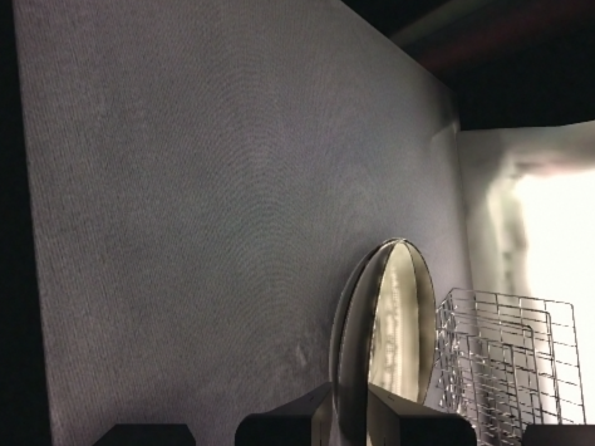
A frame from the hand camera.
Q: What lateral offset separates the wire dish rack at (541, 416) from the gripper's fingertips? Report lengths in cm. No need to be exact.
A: 25 right
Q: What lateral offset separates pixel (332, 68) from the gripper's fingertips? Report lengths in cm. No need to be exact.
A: 1 left
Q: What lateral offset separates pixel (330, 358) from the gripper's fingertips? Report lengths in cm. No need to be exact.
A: 1 left
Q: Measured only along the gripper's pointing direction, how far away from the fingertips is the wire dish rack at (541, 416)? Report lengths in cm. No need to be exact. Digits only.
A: 17
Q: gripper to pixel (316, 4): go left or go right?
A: left
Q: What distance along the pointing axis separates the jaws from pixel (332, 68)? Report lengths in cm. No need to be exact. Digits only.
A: 5
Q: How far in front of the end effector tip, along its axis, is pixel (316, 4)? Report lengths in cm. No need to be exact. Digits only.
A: 4
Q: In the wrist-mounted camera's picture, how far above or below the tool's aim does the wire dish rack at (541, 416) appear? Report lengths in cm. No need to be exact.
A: 13 down
